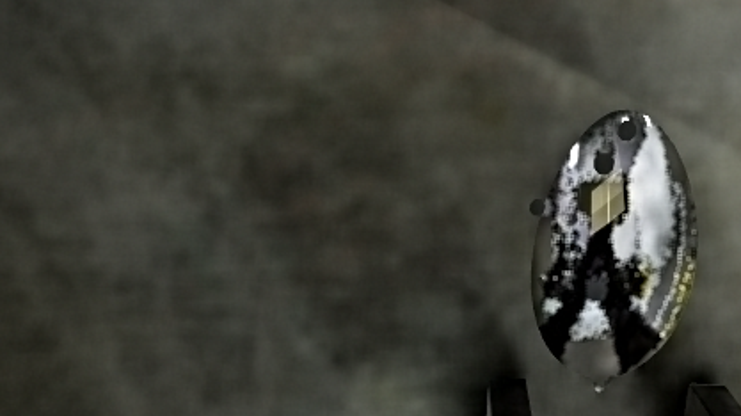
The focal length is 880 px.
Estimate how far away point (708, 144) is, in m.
0.15
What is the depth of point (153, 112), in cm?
13.9
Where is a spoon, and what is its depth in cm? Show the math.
Pixel: (590, 244)
Edge pixels: (611, 112), (617, 374)
Span in pixels = √((617 − 611)² + (374 − 112)²) = 262 px
Real span ≈ 4.8 cm
Distance from the camera = focal length × real span / span in pixels = 880 × 4.8 / 262 = 16.1 cm
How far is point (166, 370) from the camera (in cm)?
15.2
